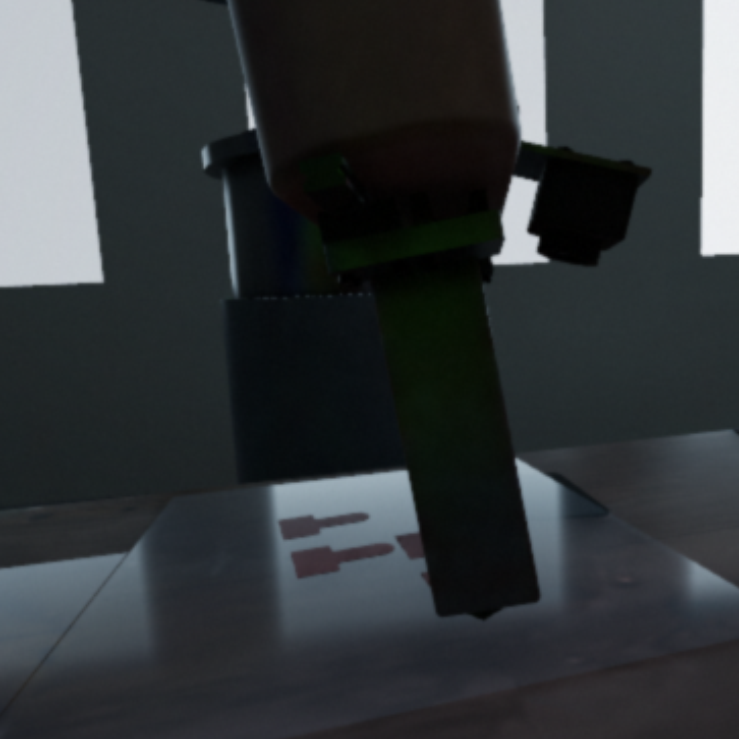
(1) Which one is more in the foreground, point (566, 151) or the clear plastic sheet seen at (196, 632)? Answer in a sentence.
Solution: Point (566, 151) is closer to the camera.
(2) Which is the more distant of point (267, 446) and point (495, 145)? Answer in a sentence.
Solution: Point (267, 446) is deeper.
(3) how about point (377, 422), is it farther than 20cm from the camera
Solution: Yes.
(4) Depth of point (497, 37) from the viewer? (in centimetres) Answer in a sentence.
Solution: Point (497, 37) sits about 10.6cm away.
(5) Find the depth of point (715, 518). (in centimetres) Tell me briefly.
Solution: Somewhere near 24.5cm.
